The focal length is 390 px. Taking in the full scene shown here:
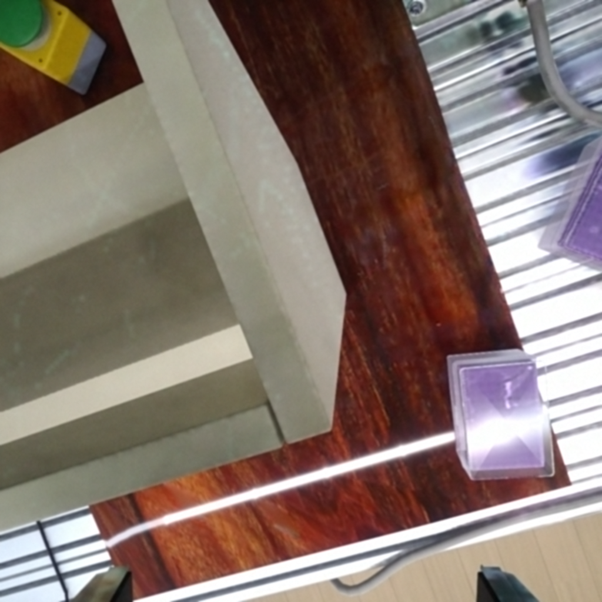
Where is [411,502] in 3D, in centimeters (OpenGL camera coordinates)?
(13.8, -25.2, -48.9)

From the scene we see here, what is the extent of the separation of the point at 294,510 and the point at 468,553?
1.065 meters

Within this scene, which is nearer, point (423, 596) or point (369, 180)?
point (369, 180)

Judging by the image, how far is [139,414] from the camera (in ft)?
0.469

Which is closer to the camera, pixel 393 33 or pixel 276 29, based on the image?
pixel 393 33

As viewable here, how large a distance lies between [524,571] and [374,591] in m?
0.481

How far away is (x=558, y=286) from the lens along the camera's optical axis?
1.455 ft

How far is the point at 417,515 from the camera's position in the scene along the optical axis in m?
0.490

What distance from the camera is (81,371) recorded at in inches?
9.12

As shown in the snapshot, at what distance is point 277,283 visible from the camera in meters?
0.095

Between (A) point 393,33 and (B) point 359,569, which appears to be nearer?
(A) point 393,33

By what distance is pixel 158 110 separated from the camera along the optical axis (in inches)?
3.62

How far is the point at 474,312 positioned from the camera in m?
0.457

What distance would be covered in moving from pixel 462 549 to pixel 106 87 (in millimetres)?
1513

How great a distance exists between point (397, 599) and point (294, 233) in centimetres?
155.5

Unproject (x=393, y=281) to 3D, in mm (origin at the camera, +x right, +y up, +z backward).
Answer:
(109, 23, -465)

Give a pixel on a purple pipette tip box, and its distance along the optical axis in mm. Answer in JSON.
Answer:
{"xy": [502, 434], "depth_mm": 407}

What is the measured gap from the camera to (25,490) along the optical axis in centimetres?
10.8
